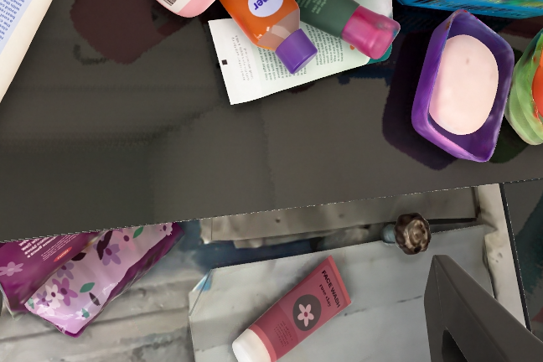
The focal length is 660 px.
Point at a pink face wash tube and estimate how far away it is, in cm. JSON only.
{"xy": [317, 297], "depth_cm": 76.9}
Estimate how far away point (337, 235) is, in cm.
83.0
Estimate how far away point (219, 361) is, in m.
0.73
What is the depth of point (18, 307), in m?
0.62
